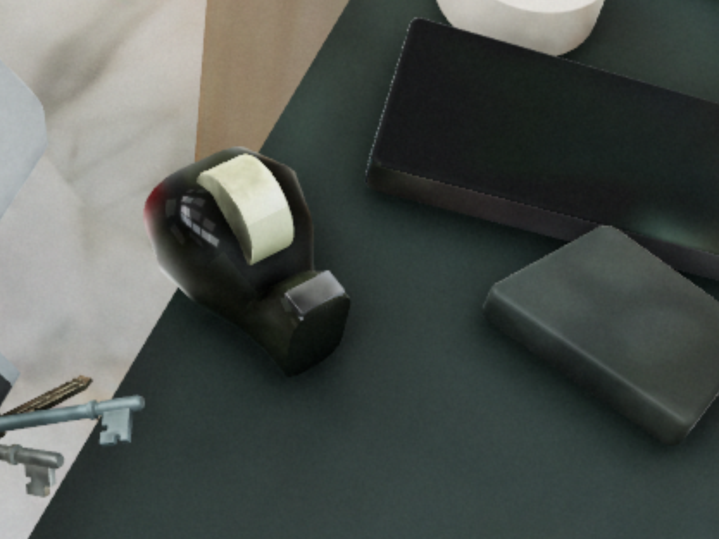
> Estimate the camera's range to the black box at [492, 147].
0.630 metres.
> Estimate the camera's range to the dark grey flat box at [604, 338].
0.576 metres.
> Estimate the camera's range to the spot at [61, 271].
1.257 metres.
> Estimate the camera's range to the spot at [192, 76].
1.412 metres.
